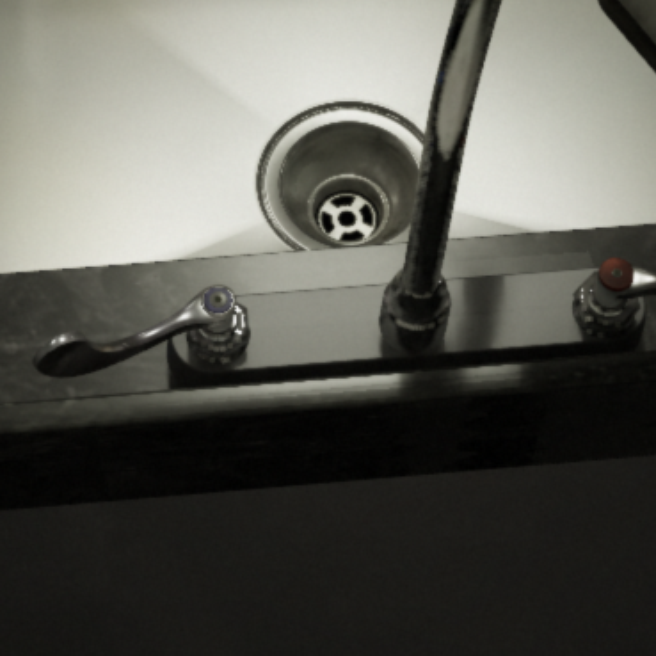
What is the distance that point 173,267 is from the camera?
1.186m

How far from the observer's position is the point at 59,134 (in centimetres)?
138.3

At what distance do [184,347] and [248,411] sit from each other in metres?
0.107

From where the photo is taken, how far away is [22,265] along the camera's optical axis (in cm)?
134.2

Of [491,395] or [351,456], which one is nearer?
[491,395]

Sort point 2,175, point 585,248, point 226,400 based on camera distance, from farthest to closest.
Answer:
point 2,175, point 585,248, point 226,400

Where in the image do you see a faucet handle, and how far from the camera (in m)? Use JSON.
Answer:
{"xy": [619, 281], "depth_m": 1.120}

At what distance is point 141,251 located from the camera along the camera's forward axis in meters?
1.353

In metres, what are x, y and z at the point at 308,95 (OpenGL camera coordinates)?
(-0.012, 0.148, -1.409)

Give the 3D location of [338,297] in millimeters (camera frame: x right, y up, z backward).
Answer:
(6, 16, -1156)

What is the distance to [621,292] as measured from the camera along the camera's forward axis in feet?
3.678

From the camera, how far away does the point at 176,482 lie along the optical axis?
1134 mm

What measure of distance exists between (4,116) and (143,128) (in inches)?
3.43

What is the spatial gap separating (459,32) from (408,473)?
11.40 inches

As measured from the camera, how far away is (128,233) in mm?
1358

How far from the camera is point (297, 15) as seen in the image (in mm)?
1431

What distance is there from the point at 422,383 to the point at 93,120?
418mm

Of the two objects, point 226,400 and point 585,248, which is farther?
point 585,248
